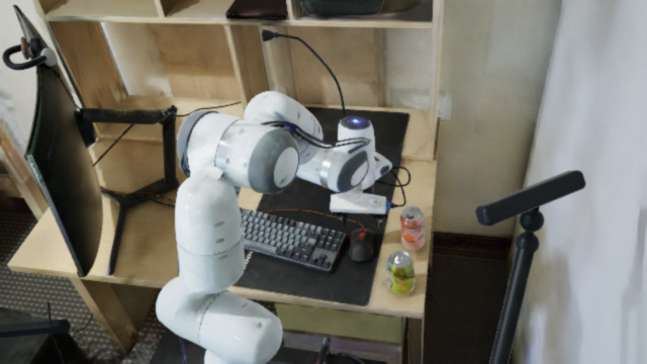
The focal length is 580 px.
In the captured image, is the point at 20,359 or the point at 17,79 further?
the point at 17,79

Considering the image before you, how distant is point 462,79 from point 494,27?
0.212m

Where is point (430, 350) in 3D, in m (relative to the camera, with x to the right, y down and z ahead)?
(0.413, 0.651, 2.256)

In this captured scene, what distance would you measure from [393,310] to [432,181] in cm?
48.6

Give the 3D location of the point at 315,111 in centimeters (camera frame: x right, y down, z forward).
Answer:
(-2.7, -25.2, 209.3)

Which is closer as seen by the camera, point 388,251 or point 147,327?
point 388,251

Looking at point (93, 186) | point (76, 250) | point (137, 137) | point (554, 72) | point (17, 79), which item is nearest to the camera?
point (76, 250)

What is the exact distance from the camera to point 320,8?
1.596 metres

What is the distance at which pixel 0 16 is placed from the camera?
86.03 inches

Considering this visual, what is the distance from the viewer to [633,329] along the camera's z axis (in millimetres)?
934

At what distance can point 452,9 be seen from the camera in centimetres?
181.1

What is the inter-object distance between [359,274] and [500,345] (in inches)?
28.93

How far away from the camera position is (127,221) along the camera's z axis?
5.922 feet

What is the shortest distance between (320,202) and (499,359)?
987 mm

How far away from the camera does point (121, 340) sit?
2.289 metres

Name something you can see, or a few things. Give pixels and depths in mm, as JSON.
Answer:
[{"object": "yellow-green can", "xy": [396, 266], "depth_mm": 1445}, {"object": "black desk lamp", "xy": [271, 35], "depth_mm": 1618}, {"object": "computer monitor", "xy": [58, 148], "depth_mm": 1326}, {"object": "black computer mouse", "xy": [361, 239], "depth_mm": 1620}]

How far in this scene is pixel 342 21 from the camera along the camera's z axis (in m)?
1.602

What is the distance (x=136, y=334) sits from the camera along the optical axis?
2403 mm
